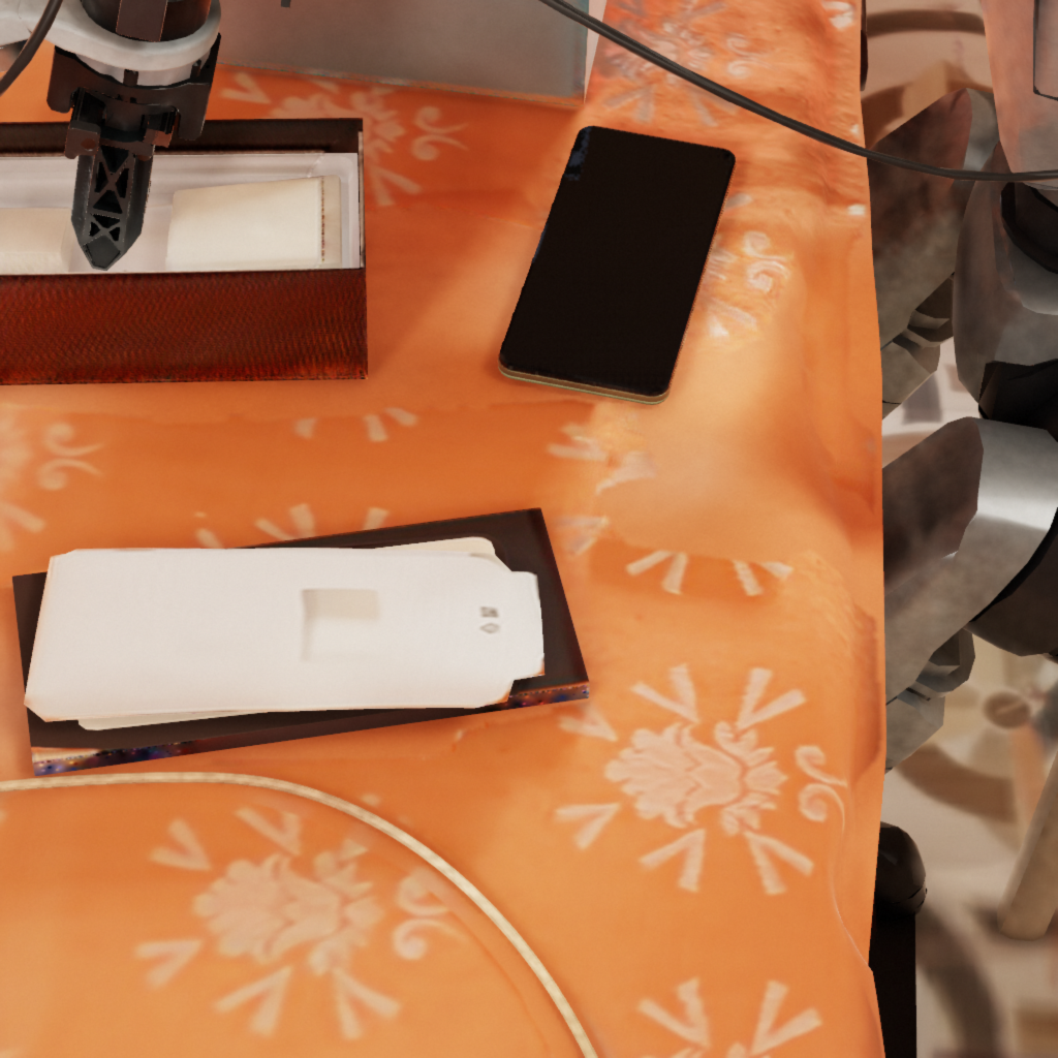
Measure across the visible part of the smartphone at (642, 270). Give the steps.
Physical size ≈ 7.3 cm
Edge pixels: (539, 240), (700, 288)
Size in pixels = √((700 - 539)² + (288 - 240)²) = 168 px
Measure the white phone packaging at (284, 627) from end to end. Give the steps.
Physical size ≈ 18.8 cm
Edge pixels: (35, 636), (541, 619)
Size in pixels = √((541 - 35)² + (636 - 619)²) = 506 px
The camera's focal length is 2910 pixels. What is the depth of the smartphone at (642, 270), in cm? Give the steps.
Depth = focal length × physical size / size in pixels = 2910 × 7.3 / 168 = 126.4 cm
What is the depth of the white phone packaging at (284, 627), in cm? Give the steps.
Depth = focal length × physical size / size in pixels = 2910 × 18.8 / 506 = 108.1 cm
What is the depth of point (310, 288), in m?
1.163
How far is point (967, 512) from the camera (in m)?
1.270
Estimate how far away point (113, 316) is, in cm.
116.9
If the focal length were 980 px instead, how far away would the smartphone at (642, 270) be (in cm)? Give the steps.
Depth = focal length × physical size / size in pixels = 980 × 7.3 / 168 = 42.6 cm
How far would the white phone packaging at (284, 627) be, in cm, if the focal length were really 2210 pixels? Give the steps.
Depth = focal length × physical size / size in pixels = 2210 × 18.8 / 506 = 82.1 cm
